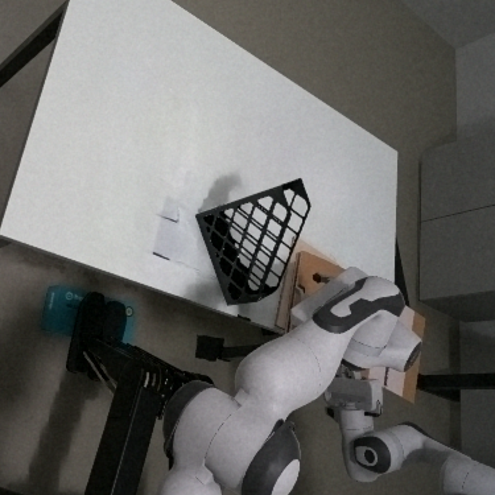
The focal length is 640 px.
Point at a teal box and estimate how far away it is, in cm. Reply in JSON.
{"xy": [58, 313], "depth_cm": 204.4}
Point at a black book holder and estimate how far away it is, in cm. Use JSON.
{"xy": [238, 279], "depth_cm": 161.1}
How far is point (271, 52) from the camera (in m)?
3.098
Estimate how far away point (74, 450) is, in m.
1.991
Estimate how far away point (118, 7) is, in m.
1.567
